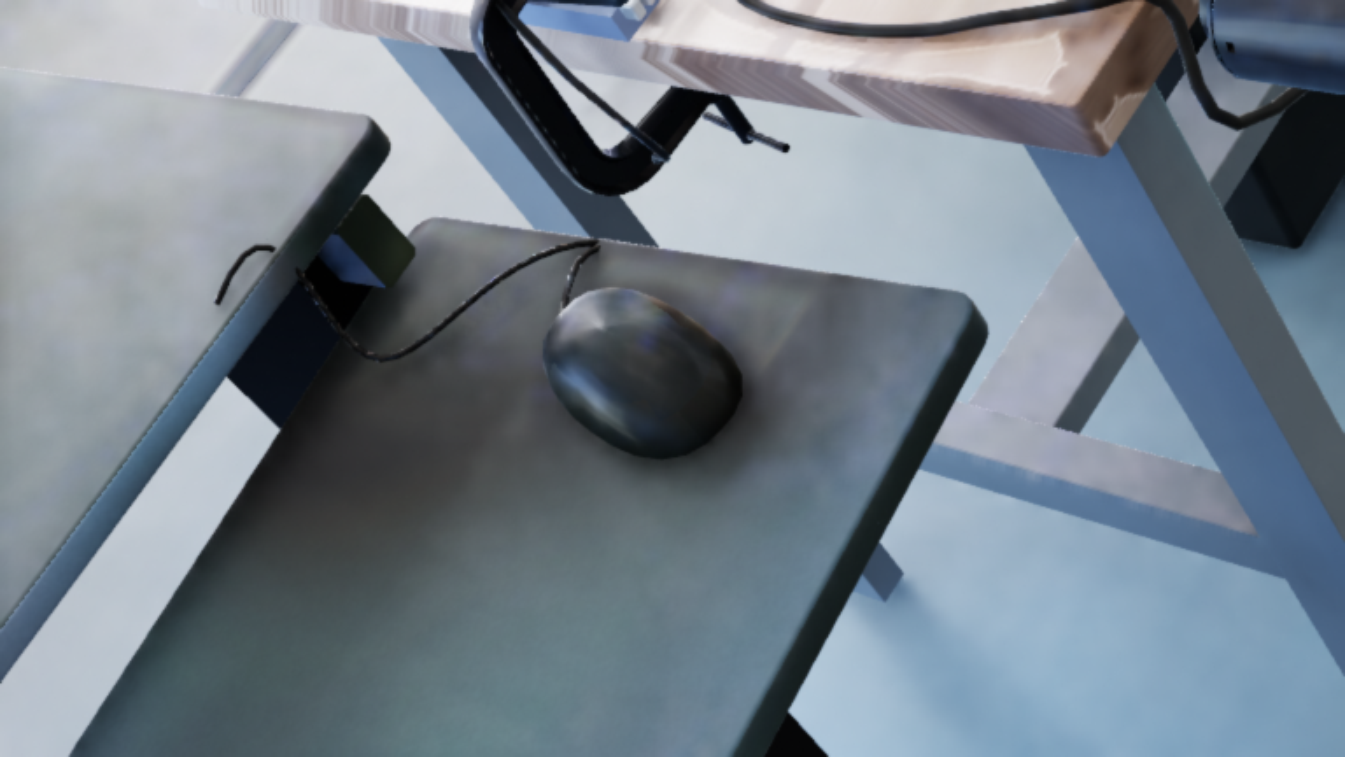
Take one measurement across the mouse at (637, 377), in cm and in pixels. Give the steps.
True span ≈ 6.4 cm
Edges: (598, 436), (681, 312)
Span in pixels = √((681 − 598)² + (436 − 312)²) = 149 px
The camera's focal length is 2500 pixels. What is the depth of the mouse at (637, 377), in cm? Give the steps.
Depth = focal length × true span / span in pixels = 2500 × 6.4 / 149 = 107.4 cm
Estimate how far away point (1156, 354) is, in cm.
144.3
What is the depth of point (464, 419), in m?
1.129
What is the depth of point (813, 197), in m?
2.529
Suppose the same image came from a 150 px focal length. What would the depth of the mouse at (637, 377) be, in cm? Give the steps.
Depth = focal length × true span / span in pixels = 150 × 6.4 / 149 = 6.4 cm
